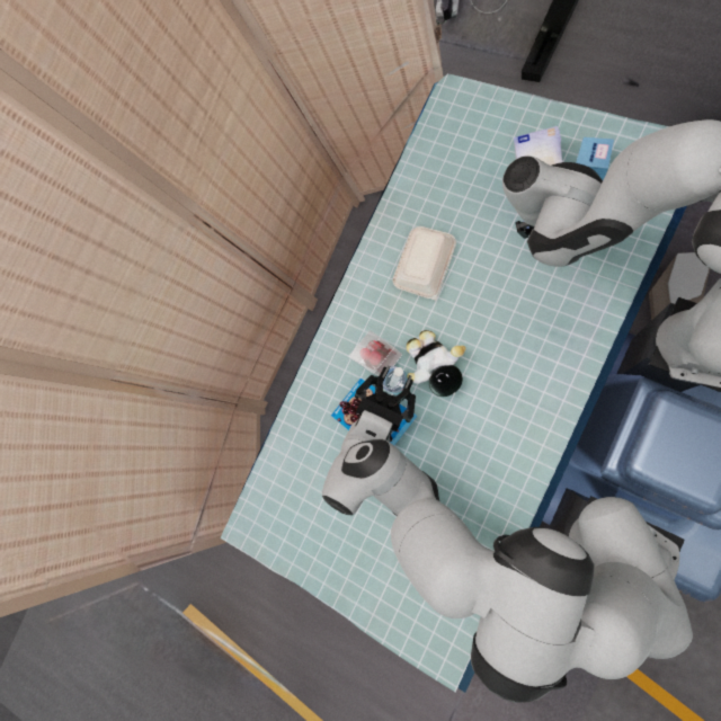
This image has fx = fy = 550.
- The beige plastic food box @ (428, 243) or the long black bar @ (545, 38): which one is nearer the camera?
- The beige plastic food box.
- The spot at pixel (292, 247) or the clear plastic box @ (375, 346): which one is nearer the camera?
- The clear plastic box @ (375, 346).
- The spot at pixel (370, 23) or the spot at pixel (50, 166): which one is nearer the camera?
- The spot at pixel (50, 166).
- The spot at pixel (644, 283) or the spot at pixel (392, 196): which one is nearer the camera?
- The spot at pixel (644, 283).
